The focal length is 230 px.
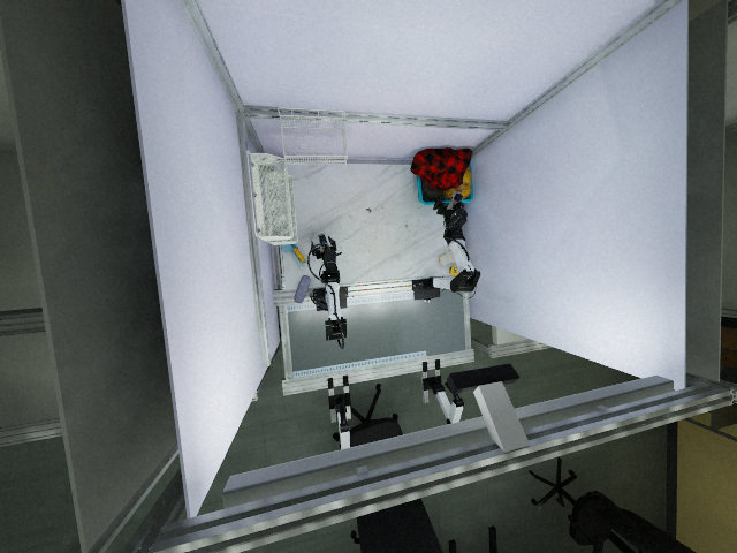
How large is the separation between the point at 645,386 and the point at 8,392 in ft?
8.055

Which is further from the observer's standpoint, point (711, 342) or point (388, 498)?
point (711, 342)

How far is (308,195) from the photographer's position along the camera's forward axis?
129.9 cm

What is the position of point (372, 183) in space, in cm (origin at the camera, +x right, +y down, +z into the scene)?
(2.4, -55.4, 137.3)

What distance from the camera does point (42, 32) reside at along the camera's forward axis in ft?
1.201

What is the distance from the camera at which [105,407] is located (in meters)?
0.417

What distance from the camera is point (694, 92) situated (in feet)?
2.203

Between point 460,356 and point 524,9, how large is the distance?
1576 millimetres

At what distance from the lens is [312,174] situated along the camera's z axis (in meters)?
1.299

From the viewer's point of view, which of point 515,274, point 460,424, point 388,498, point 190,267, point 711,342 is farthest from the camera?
point 515,274

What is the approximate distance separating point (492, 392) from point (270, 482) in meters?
0.474

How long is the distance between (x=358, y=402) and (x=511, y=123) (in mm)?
2362

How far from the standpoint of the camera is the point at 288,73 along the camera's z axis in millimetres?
749

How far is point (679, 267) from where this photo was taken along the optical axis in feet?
2.074

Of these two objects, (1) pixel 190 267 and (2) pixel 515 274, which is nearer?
(1) pixel 190 267

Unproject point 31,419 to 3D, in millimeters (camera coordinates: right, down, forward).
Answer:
(-1595, 679, 1088)

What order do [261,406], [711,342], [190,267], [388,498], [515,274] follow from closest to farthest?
[388,498] < [190,267] < [711,342] < [515,274] < [261,406]

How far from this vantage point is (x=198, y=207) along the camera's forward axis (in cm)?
51.6

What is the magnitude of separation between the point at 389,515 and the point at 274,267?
1789 mm

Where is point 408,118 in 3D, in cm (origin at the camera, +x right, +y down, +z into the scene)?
(17.5, -69.6, 101.0)

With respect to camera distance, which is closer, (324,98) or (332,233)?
(324,98)

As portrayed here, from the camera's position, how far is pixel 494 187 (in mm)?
1260

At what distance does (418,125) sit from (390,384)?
2137mm
